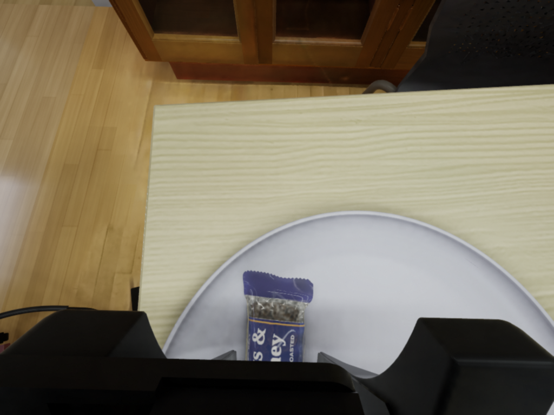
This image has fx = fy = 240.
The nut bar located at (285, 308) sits 151 mm from the camera.
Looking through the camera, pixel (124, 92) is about 1063 mm away.
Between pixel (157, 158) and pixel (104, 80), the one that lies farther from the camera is pixel (104, 80).
